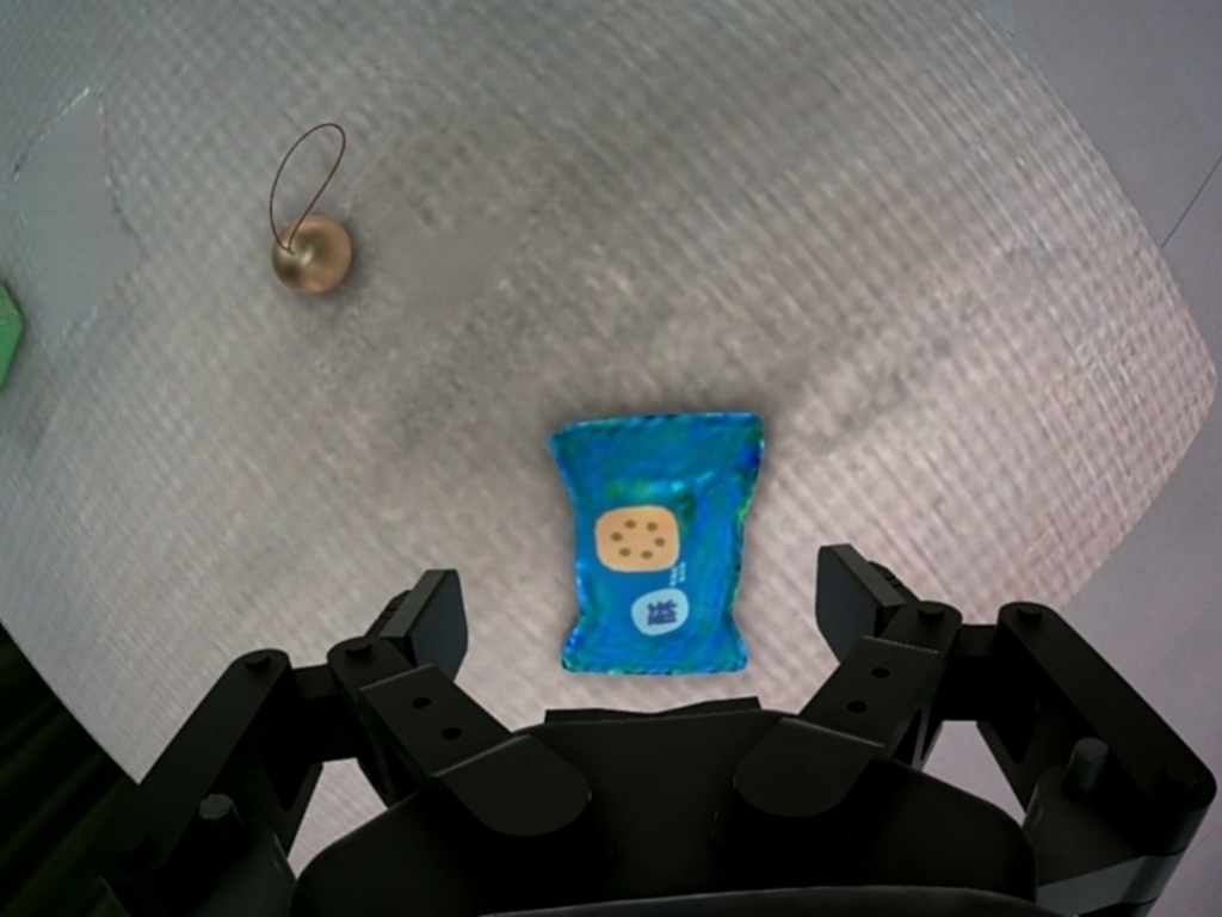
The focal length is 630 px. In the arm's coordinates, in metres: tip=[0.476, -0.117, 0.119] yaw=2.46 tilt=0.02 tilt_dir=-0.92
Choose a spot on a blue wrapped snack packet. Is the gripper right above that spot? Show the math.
Blue wrapped snack packet: pixel (680, 594)
Where the gripper would land: (637, 508)
Gap right in the picture ~ 0.014 m
Gap up in the picture ~ -0.031 m
Picture right, in the arm's axes = (cos(yaw), sin(yaw)) = (cos(2.46), sin(2.46)) = (-0.777, 0.630)
Picture up, in the arm's axes = (-sin(yaw), cos(yaw)) = (-0.630, -0.777)
Move = gap right * picture right + gap up * picture up = 0.014 * (-0.777, 0.630) + (-0.031) * (-0.630, -0.777) = (0.009, 0.033) m
New position = tip + move = (0.476, -0.117) + (0.009, 0.033) = (0.485, -0.084) m
Length of the move = sqrt(0.009**2 + 0.033**2) = 0.034 m
Lined up (within 0.02 m)? 0.034 >= 0.02, so no
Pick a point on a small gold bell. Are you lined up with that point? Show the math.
Small gold bell: pixel (322, 262)
Where the gripper would land: (637, 508)
Gap right in the picture ~ -0.106 m
Gap up in the picture ~ 0.096 m
Picture right, in the arm's axes = (cos(yaw), sin(yaw)) = (cos(2.46), sin(2.46)) = (-0.777, 0.630)
Picture up, in the arm's axes = (-sin(yaw), cos(yaw)) = (-0.630, -0.777)
Move = gap right * picture right + gap up * picture up = -0.106 * (-0.777, 0.630) + 0.096 * (-0.630, -0.777) = (0.022, -0.141) m
New position = tip + move = (0.476, -0.117) + (0.022, -0.141) = (0.498, -0.258) m
Length of the move = sqrt(0.022**2 + (-0.141)**2) = 0.143 m
Lined up (within 0.02 m)? 0.143 >= 0.02, so no
